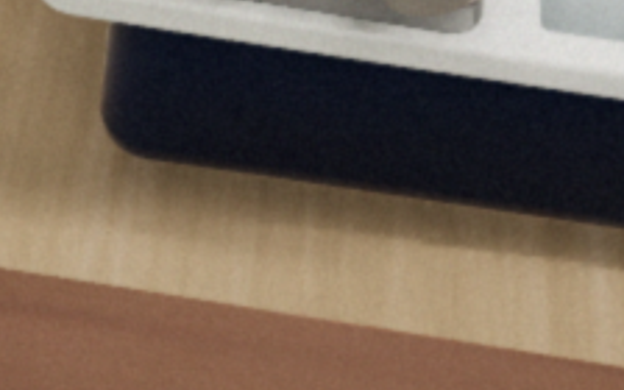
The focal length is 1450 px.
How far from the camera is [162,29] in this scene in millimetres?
385

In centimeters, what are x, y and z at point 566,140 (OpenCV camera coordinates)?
(7.4, -1.6, 42.1)

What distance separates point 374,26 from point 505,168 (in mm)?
74

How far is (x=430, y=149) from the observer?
425mm

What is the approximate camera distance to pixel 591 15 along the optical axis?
0.442 meters

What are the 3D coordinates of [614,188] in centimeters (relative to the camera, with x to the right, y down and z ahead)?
(9.1, -0.2, 43.9)

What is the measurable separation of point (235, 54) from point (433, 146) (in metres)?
0.069

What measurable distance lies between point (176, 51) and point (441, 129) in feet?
0.265

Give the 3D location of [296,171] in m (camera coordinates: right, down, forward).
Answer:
(-0.005, -0.007, 0.436)

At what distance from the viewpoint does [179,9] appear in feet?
1.230

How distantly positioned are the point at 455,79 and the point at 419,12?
1.65 inches

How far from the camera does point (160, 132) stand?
42.2 cm

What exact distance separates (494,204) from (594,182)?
0.104ft

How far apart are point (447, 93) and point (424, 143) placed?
24mm

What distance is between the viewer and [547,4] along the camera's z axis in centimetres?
43.8

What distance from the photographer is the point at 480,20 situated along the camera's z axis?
0.394 metres

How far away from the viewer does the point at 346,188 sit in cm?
44.4

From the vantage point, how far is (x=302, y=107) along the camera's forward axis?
16.17 inches
